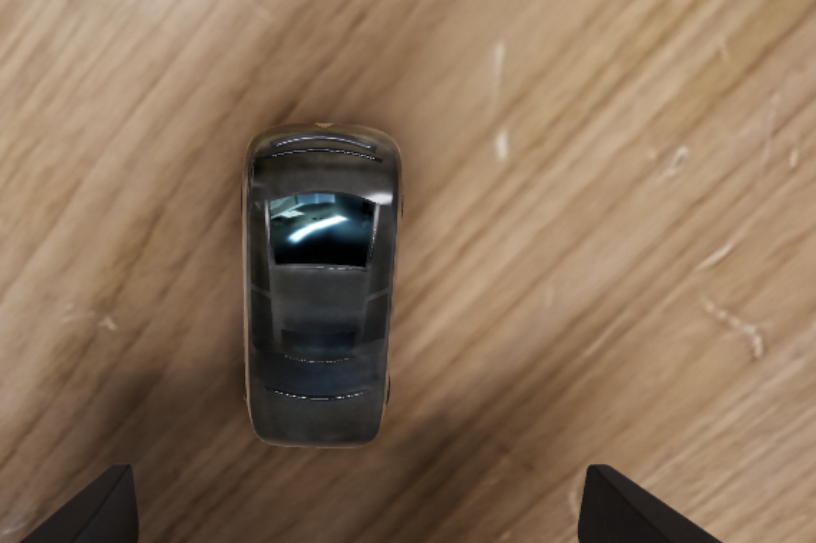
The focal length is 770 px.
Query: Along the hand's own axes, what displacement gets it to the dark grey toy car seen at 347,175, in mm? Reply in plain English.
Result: The gripper-frame move from the fingertips to the dark grey toy car seen at 347,175 is 1 millimetre to the left, 36 millimetres up and 43 millimetres forward.
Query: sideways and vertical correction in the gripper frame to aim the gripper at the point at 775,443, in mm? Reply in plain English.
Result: The sideways and vertical offset from the gripper's axis to the point at 775,443 is 102 millimetres to the right and 36 millimetres down.
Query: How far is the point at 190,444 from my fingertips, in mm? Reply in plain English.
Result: From the fingertips, the distance to the point at 190,444 comes to 78 millimetres.
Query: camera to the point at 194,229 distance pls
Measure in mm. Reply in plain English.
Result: In this image, the depth of the point at 194,229 is roughly 162 millimetres.
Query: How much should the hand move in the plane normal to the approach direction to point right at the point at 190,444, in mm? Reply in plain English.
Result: The sideways and vertical offset from the gripper's axis to the point at 190,444 is 37 millimetres to the left and 38 millimetres down.
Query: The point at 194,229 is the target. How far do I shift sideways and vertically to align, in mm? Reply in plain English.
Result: The sideways and vertical offset from the gripper's axis to the point at 194,229 is 33 millimetres to the left and 19 millimetres up.
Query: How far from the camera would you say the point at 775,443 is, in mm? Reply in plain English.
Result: The point at 775,443 has a depth from the camera of 182 millimetres.
